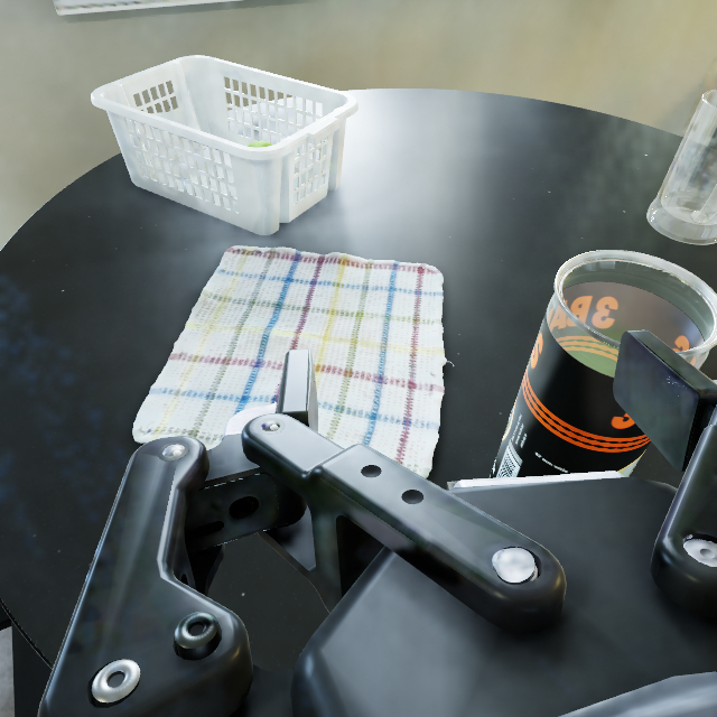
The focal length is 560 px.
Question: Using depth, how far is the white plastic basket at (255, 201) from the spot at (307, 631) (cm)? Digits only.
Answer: 45.4

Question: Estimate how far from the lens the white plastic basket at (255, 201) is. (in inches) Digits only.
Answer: 24.9

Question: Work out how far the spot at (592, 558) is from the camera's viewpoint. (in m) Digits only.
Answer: 0.081

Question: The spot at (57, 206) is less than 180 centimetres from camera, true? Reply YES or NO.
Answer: YES.

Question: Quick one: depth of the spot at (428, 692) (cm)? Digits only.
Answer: 6.4

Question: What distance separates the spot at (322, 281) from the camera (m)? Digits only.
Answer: 0.602

